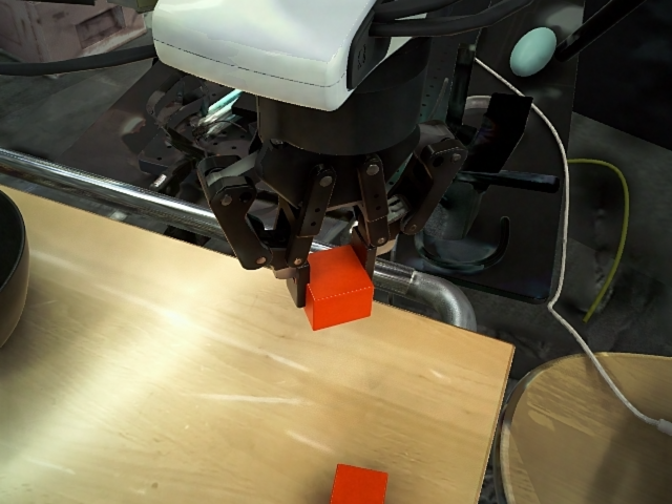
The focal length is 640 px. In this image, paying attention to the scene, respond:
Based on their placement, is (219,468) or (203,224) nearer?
(219,468)

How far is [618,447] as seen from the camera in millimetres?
503

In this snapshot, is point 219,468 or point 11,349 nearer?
point 219,468

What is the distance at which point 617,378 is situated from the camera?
546mm

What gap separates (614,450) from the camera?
0.501 meters

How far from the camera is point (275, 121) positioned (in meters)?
0.271

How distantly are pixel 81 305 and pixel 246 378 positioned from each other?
135 millimetres

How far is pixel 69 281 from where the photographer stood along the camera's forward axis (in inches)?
18.46

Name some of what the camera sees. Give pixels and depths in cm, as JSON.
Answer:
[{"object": "pale turquoise ellipsoid", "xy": [541, 39], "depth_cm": 93.9}, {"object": "red block", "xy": [336, 288], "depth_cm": 35.9}, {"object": "cable", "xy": [668, 427], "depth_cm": 48.7}]

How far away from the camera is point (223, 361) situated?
424 mm

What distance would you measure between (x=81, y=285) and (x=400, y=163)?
0.270m

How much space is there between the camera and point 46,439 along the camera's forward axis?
0.384m

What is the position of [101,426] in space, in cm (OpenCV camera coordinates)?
(-14.3, 10.6, 39.0)

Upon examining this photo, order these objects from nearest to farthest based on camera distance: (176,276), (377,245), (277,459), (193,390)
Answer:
(377,245) → (277,459) → (193,390) → (176,276)

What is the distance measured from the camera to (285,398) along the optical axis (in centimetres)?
40.6

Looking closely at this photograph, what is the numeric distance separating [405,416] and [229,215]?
18.0 centimetres

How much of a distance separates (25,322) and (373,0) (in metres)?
0.359

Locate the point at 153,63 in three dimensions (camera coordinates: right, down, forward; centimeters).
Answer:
(-28.2, -29.1, 99.4)
